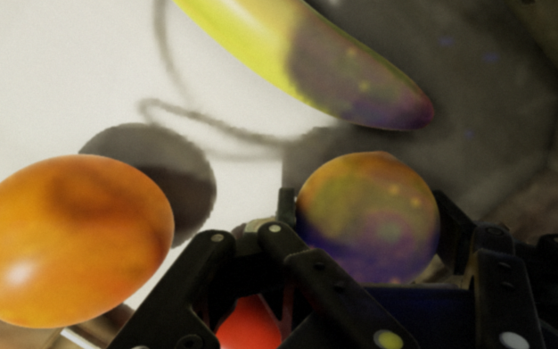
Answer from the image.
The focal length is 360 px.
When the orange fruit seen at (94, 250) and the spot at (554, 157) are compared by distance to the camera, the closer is the orange fruit seen at (94, 250).
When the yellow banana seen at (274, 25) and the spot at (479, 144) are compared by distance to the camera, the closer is the yellow banana seen at (274, 25).
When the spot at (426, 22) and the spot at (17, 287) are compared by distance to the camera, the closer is the spot at (17, 287).
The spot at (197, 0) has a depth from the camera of 123 millimeters.
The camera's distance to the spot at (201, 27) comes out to 133 millimeters.
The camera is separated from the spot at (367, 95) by 137 millimeters.
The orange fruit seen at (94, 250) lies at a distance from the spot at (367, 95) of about 115 millimeters.
